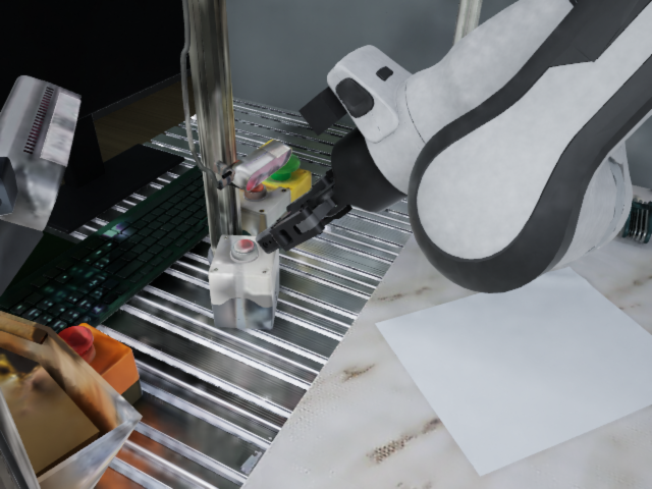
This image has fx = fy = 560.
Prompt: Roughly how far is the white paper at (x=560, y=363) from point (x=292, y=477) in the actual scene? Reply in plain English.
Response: They're about 322 mm apart.

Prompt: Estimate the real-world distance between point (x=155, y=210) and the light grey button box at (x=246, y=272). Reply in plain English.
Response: The distance is about 269 mm.

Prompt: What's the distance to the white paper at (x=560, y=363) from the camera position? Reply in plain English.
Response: Maybe 616 mm.

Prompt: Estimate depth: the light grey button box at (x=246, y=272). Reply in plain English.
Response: Close to 603 mm.

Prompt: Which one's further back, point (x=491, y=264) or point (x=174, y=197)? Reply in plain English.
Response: I think point (x=174, y=197).

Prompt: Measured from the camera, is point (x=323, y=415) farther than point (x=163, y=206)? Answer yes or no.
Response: No.

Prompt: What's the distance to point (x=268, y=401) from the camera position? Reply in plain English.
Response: Its depth is about 567 mm.

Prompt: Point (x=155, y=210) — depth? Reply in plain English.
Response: That's 804 mm.

